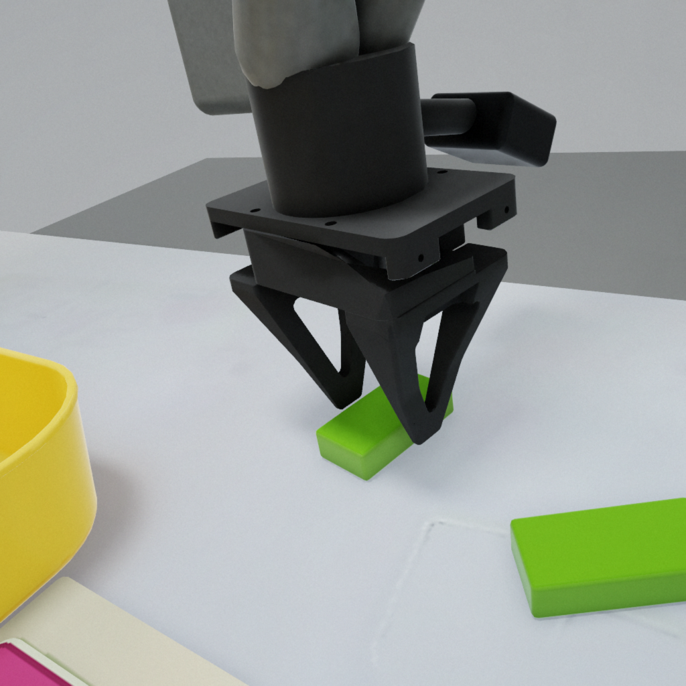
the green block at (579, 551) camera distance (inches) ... 7.9
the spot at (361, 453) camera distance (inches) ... 10.2
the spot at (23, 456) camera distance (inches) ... 8.3
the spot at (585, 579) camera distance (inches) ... 7.6
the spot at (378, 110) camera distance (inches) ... 7.9
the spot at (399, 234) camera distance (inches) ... 7.4
